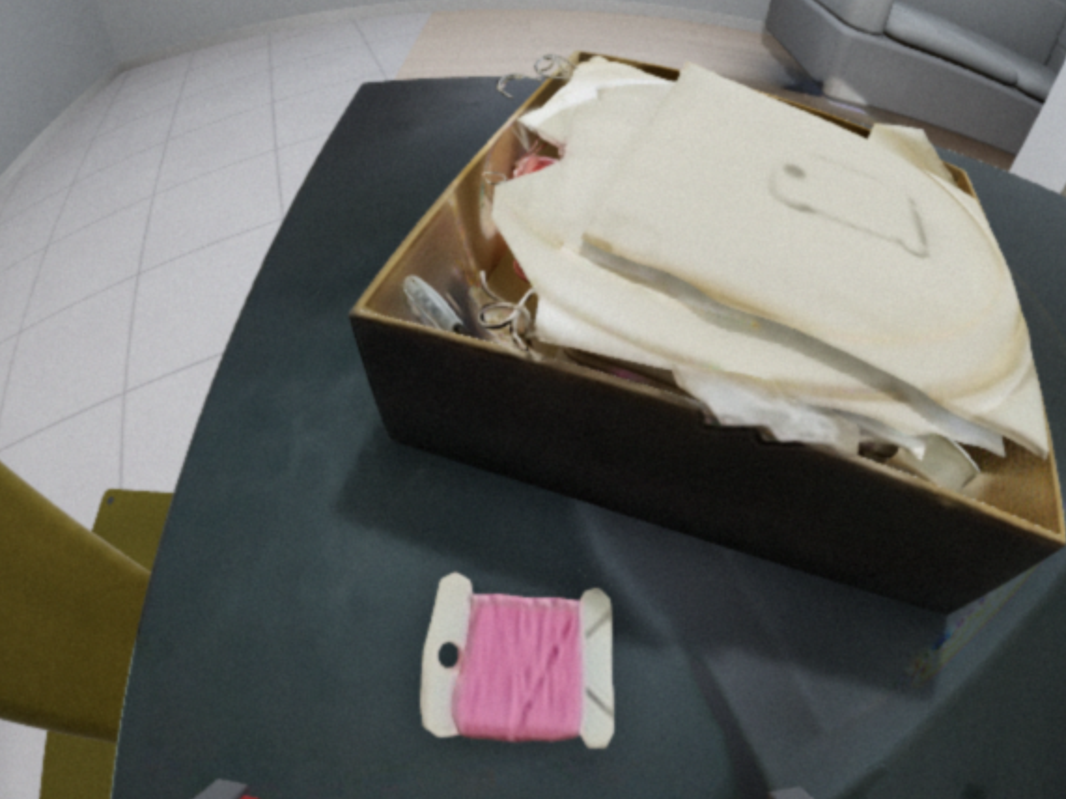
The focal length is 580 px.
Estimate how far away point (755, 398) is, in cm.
9.5
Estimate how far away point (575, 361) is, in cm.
14.3
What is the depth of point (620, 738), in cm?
11.7
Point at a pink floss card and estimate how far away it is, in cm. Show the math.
Position in the image: (534, 646)
Edge pixels: (424, 653), (612, 667)
Size in pixels = √((612 - 424)² + (667 - 653)²) = 189 px
Physical size ≈ 4.2 cm
Depth = focal length · physical size / size in pixels = 580 · 4.2 / 189 = 12.9 cm
